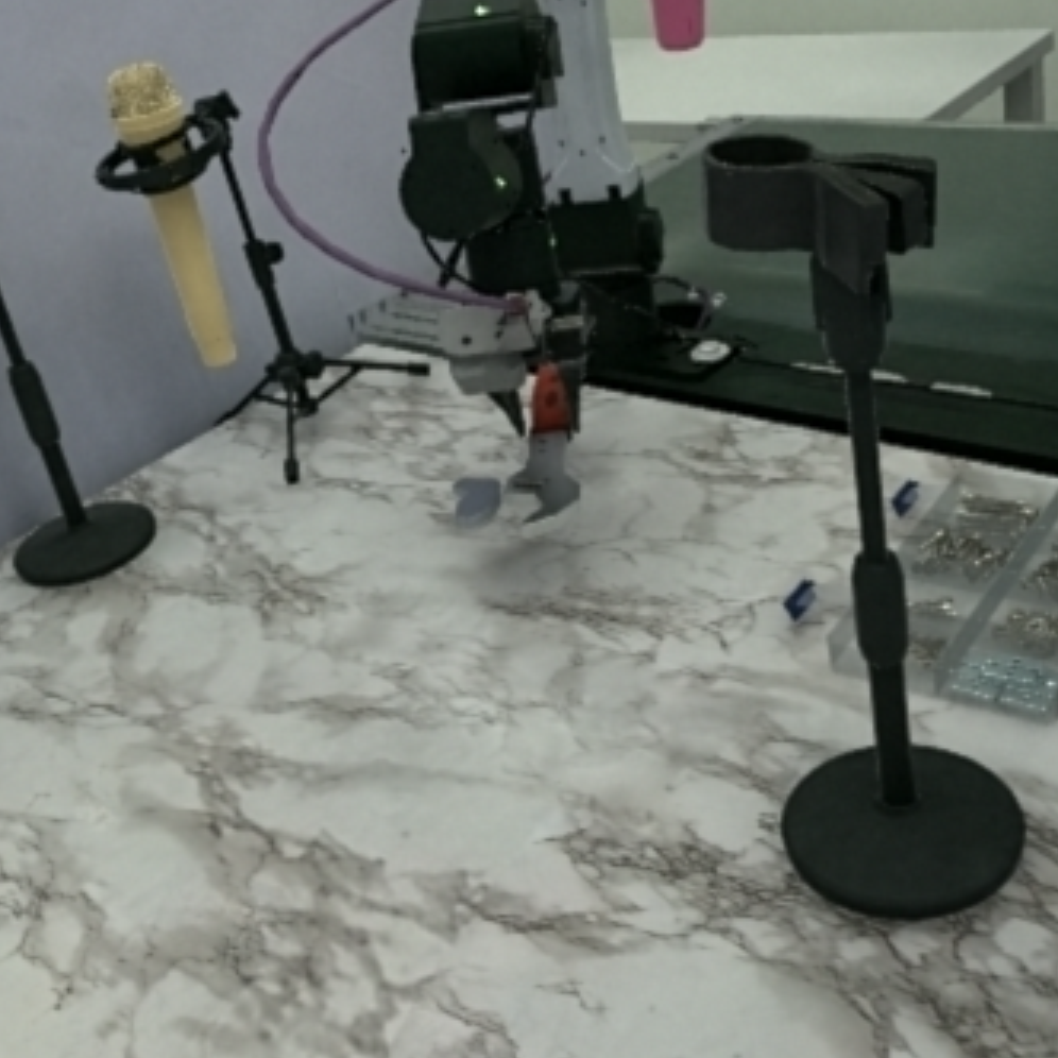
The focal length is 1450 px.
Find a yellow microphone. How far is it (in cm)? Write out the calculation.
Location: (208, 304)
Edge pixels: (170, 191), (226, 364)
Apparent span = √((226 − 170)² + (364 − 191)²) = 182 px
True span ≈ 14.1 cm
Distance = focal length × true span ÷ apparent span = 1450 × 14.1 ÷ 182 = 112.3 cm
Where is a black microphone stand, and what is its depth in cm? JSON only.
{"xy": [941, 820], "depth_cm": 66.2}
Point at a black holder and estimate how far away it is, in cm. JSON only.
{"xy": [65, 559], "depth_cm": 107.1}
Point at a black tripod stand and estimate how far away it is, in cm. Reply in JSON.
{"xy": [288, 368], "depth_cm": 119.7}
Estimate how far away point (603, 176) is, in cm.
112.4
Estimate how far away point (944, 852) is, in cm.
64.8
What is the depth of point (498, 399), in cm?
95.0
